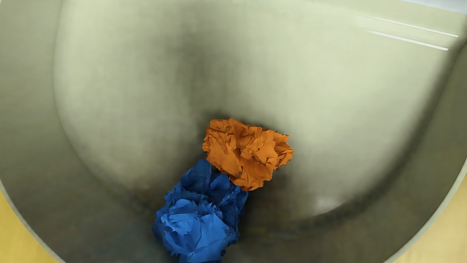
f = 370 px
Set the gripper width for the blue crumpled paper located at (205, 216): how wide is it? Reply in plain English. I'd estimate 0.037 m.
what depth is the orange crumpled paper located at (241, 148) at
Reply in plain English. Maybe 0.163 m.
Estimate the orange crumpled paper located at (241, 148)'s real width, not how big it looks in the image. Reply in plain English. Close to 0.037 m.
